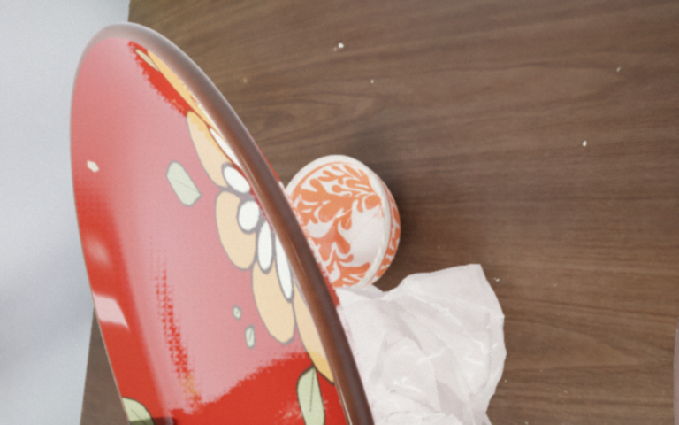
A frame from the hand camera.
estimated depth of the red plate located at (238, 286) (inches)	5.6
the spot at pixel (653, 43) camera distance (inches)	17.0
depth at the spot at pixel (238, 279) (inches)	5.6
